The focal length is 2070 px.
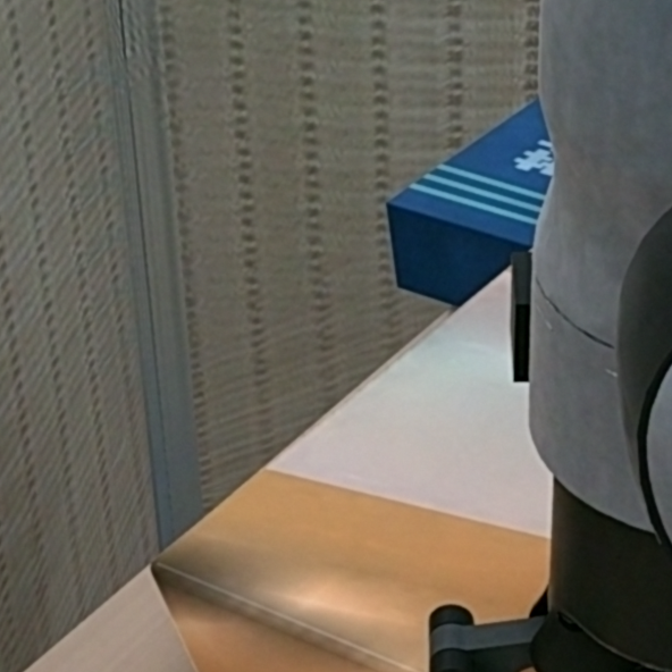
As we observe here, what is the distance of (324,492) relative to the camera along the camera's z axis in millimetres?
688

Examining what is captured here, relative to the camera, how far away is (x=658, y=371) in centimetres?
31.7

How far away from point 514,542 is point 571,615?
0.16 metres

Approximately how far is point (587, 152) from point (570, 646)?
0.495ft

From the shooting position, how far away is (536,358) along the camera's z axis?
18.42 inches

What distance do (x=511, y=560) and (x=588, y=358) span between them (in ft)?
0.72

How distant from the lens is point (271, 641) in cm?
63.9

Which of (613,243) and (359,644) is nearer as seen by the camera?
(613,243)

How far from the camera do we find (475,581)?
64.4cm

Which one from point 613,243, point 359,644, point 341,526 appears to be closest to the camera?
point 613,243

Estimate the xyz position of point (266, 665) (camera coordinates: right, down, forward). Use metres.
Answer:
(-0.022, 0.104, 0.647)

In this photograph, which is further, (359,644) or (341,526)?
(341,526)

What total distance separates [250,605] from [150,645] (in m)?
0.10

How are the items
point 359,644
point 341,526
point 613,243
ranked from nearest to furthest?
1. point 613,243
2. point 359,644
3. point 341,526

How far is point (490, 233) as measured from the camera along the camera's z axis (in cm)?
88.2

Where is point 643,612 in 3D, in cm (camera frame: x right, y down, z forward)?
(7.1, 6.4, 47.9)

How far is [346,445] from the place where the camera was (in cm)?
71.1

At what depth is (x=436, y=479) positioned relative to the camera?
2.272ft

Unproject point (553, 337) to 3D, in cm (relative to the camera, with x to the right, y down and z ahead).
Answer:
(4.8, 0.0, 45.3)

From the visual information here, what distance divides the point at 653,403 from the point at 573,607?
0.19m

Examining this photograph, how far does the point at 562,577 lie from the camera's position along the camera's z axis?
50.0 centimetres

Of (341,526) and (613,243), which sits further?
(341,526)

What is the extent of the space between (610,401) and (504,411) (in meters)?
0.28
